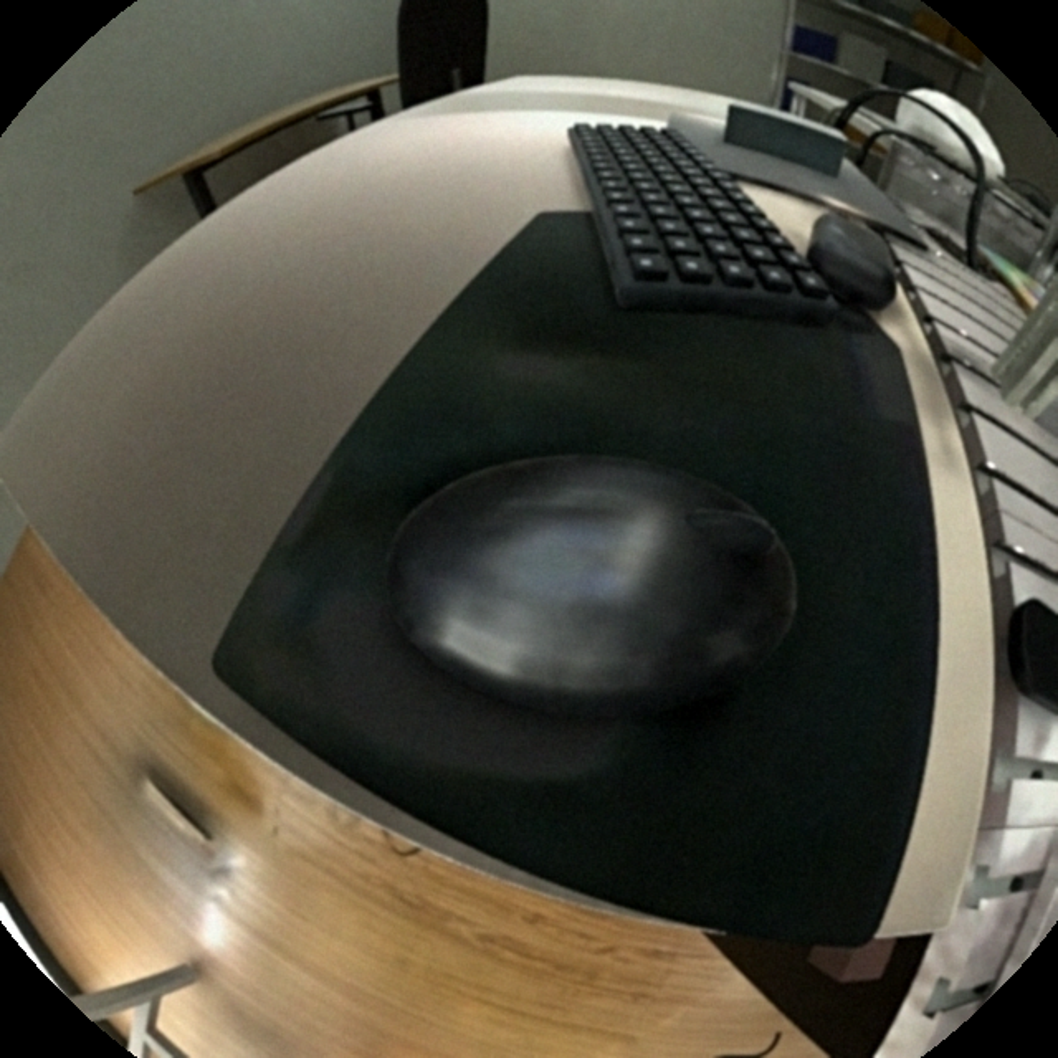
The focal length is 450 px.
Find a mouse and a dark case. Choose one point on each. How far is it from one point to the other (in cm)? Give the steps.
Mouse: at (523, 562), depth ≈ 7.7 cm
Dark case: at (744, 119), depth ≈ 26.5 cm
Offset in the image plane ≈ 43.6 cm
Depth offset = 26.5 − 7.7 = 18.8 cm
Distance = √(offset in the image plane² + depth offset²) = √(43.6² + 18.8²) = 47.5 cm
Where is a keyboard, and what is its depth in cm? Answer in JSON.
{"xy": [652, 189], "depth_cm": 18.4}
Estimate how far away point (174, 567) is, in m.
0.117
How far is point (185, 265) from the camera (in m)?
0.245
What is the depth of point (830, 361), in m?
0.144
